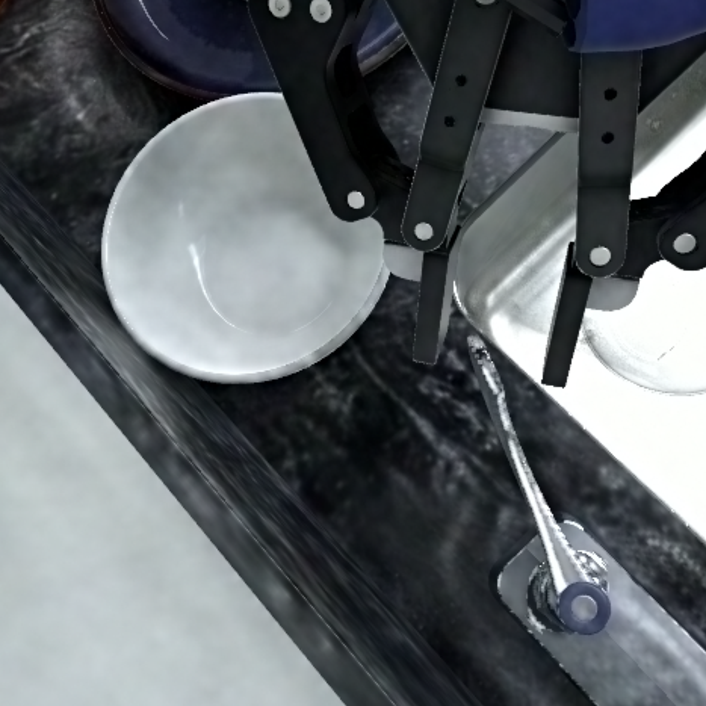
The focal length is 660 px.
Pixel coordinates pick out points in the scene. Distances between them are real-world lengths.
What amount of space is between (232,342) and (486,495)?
14.5cm

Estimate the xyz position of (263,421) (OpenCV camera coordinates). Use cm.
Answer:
(-4.5, 3.5, 33.5)

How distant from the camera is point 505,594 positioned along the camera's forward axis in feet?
0.92

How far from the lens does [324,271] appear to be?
34.0cm

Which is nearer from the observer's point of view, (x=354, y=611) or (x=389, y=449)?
(x=354, y=611)

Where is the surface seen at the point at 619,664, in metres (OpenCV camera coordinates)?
(0.109, 0.128, 0.264)

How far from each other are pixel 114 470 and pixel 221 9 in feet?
0.97

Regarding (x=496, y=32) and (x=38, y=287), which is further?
(x=38, y=287)

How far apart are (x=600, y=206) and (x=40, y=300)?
206 mm

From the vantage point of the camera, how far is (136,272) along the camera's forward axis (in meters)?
0.33

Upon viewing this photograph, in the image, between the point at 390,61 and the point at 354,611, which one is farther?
the point at 390,61

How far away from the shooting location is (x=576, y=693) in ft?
0.92

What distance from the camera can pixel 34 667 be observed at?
0.11 m

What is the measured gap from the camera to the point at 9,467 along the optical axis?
0.16m

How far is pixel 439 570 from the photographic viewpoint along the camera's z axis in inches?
11.93

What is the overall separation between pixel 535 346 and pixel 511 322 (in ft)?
0.08

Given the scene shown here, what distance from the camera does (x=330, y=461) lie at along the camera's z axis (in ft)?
1.06
